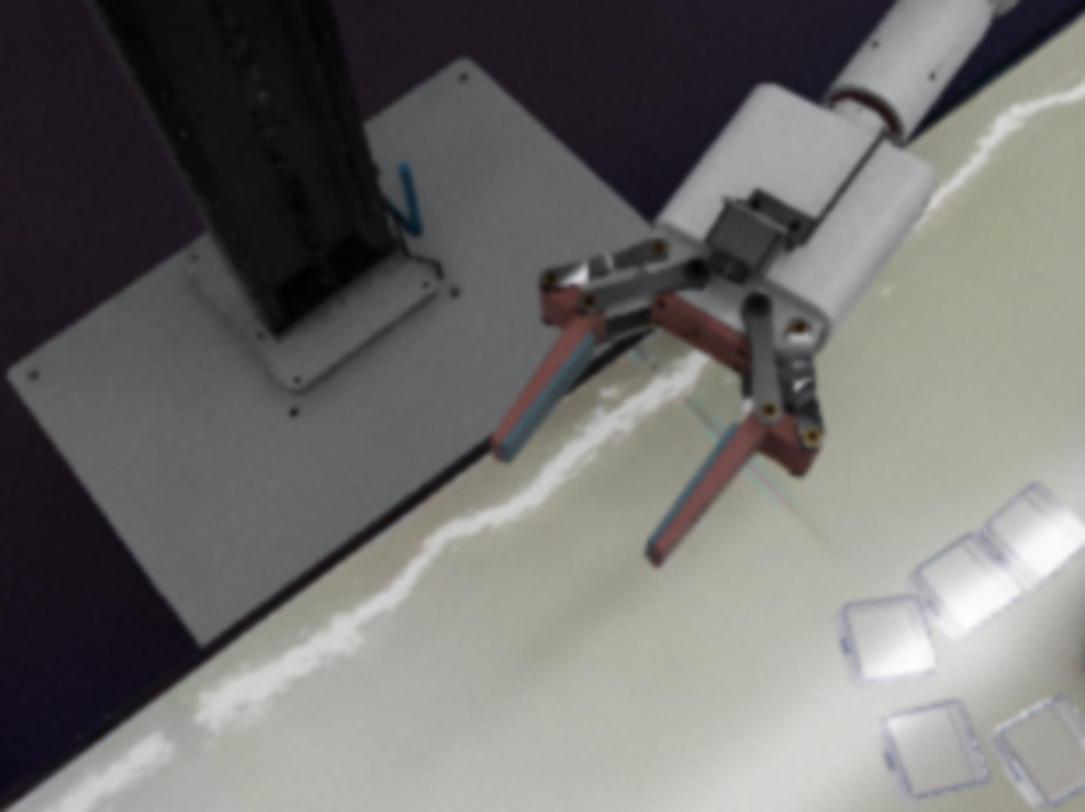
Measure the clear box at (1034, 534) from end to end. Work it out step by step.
Actual span ≈ 4.1 cm
Edge pixels: (1002, 563), (1066, 507)
Span in the image = √((1066 − 1002)² + (563 − 507)²) = 85 px
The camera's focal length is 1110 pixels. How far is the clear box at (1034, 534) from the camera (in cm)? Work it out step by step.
Depth = focal length × actual span / span in the image = 1110 × 4.1 / 85 = 53.5 cm
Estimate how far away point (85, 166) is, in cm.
163.2
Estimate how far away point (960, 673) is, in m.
0.52
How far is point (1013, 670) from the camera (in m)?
0.52
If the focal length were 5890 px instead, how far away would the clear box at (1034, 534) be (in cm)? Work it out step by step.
Depth = focal length × actual span / span in the image = 5890 × 4.1 / 85 = 284.1 cm
